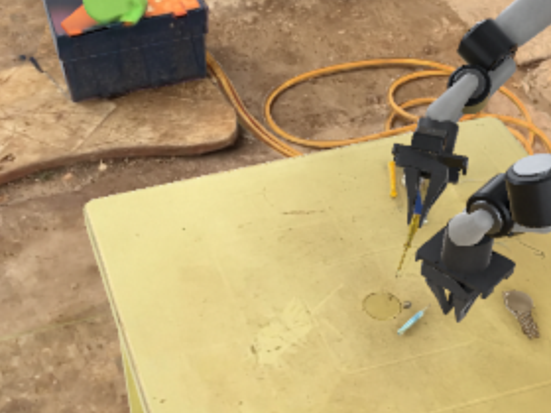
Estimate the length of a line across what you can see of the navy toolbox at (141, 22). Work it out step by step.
Real size ≈ 42.9 cm
Edge pixels: (53, 38), (210, 10)
Size in pixels = √((210 - 53)² + (38 - 10)²) = 159 px
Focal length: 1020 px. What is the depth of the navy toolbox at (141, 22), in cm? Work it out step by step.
Depth = focal length · real size / size in pixels = 1020 · 42.9 / 159 = 275.2 cm
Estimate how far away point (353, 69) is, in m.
2.92
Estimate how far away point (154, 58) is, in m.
2.77
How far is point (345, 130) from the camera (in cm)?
272.0
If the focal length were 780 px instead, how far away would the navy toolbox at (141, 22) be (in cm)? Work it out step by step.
Depth = focal length · real size / size in pixels = 780 · 42.9 / 159 = 210.5 cm
